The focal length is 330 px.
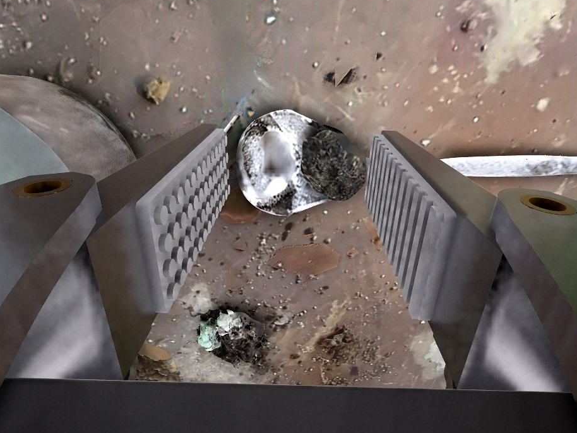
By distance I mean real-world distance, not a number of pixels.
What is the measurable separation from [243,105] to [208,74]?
23 mm

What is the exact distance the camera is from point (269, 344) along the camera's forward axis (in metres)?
0.260

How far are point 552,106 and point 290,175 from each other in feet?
0.509

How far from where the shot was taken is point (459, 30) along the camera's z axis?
0.164m

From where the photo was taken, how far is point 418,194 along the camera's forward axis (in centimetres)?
5.8

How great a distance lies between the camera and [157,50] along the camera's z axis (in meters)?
0.169

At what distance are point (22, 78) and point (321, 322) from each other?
227mm

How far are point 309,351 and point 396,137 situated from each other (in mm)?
215

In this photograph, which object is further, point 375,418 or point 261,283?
point 261,283

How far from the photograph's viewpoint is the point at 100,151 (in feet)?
0.525

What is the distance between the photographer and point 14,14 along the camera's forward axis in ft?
0.537

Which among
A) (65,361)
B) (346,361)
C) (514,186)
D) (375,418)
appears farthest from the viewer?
(346,361)

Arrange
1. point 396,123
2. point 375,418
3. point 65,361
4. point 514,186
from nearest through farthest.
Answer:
point 375,418 → point 65,361 → point 396,123 → point 514,186

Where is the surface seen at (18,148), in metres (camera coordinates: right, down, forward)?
(-0.087, -0.023, 0.112)

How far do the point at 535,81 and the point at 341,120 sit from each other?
0.108m

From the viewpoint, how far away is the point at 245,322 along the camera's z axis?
23.5 cm

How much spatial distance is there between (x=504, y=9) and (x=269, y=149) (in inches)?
5.47

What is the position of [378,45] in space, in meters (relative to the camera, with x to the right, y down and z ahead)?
(0.047, -0.089, 0.167)

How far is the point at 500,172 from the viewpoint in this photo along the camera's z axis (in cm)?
19.1

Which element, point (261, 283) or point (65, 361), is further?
point (261, 283)

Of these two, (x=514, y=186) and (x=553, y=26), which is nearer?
(x=553, y=26)

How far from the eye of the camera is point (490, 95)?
0.585 ft

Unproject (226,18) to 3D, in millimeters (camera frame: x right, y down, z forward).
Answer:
(-30, -98, 162)
